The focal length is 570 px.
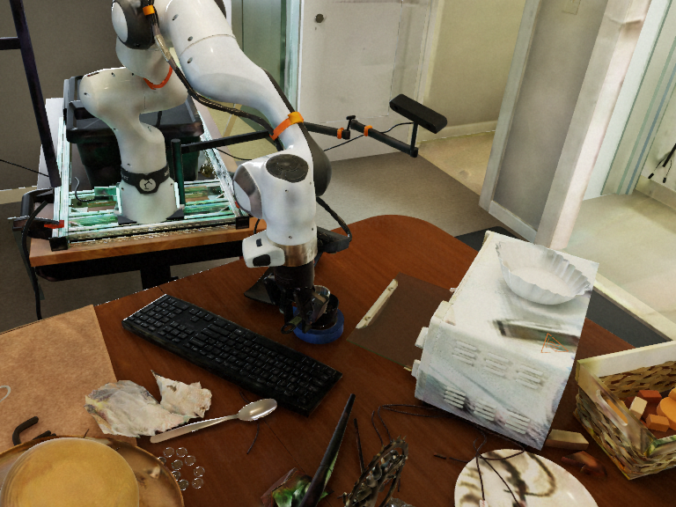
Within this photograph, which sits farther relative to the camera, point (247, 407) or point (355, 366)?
point (355, 366)

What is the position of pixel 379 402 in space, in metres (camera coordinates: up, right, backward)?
(-0.273, 0.076, -1.050)

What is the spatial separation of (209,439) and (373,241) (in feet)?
2.393

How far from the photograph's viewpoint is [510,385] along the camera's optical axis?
91.8 cm

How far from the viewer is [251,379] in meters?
1.047

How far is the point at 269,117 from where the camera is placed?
1066mm

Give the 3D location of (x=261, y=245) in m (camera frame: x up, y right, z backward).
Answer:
(0.014, -0.131, -0.990)

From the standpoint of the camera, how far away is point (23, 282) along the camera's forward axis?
98.22 inches

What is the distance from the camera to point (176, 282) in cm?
131.1

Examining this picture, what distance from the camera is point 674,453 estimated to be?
0.906 metres

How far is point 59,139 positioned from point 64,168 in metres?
0.231

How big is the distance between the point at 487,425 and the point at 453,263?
1.790ft

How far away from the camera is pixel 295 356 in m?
1.110

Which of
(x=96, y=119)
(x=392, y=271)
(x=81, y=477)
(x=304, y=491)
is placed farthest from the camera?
(x=96, y=119)

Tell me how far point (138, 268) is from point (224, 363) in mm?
597

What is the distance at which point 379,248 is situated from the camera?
4.903 feet

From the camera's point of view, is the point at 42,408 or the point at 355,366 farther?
the point at 355,366
